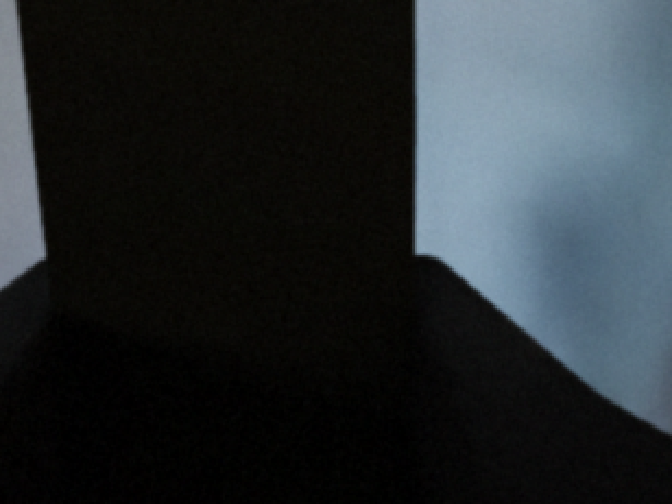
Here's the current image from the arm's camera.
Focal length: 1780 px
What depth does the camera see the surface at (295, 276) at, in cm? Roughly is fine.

10 cm

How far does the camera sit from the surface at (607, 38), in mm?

227 mm

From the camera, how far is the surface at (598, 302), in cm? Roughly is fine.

24 cm

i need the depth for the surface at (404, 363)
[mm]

107 mm

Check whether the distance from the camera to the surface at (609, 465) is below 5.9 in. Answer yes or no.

yes

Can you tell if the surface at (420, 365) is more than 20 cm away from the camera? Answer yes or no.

no

